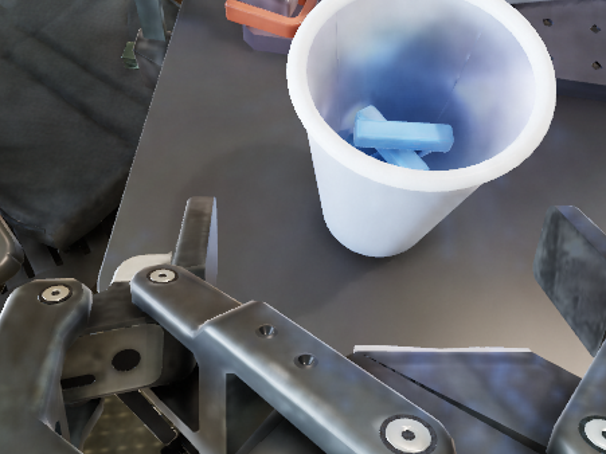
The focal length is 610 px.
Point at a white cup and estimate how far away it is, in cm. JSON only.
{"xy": [410, 39], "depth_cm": 24.3}
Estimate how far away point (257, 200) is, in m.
0.30
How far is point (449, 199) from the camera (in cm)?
21.3
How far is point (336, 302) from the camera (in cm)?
28.2
